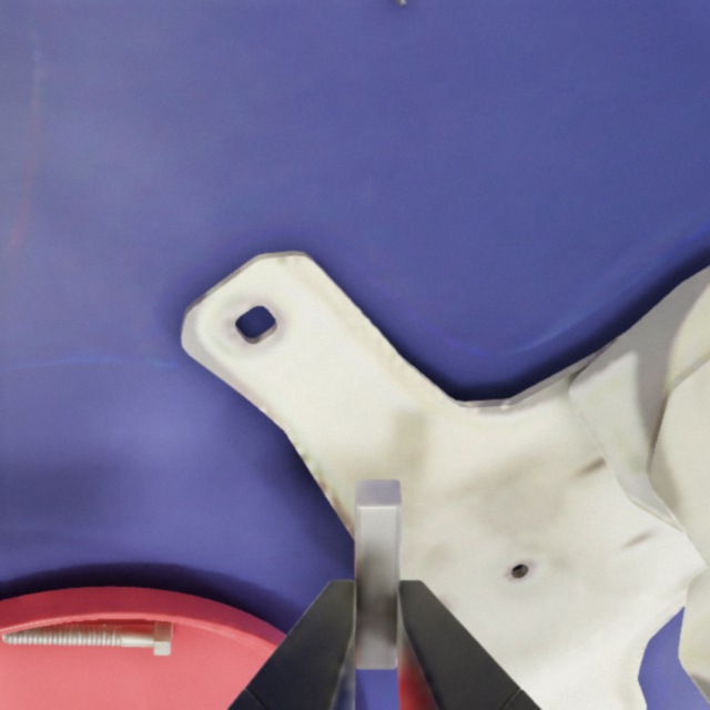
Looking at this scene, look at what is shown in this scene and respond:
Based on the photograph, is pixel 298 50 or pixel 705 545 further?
pixel 298 50

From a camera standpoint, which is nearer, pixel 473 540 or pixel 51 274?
pixel 51 274

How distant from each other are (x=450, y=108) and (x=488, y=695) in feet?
0.33

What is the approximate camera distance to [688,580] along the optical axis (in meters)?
0.20

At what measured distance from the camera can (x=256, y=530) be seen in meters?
0.18

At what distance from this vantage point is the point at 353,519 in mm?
169

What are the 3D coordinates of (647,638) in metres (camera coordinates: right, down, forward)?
(0.076, 0.074, 0.222)

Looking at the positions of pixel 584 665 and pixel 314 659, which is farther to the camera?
pixel 584 665

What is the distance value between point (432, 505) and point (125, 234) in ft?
0.26

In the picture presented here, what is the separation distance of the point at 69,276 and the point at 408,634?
0.09m

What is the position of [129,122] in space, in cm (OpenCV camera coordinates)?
(-3.8, -3.9, 14.2)

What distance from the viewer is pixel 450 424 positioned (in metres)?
0.17

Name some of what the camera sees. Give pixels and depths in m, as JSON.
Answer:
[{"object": "metal bolt", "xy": [151, 634], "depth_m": 0.180}]

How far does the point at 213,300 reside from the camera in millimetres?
155

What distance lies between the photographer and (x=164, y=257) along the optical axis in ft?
0.50

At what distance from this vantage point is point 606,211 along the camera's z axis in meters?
0.17

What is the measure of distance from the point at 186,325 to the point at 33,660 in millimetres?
84

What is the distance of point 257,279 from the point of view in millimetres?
155
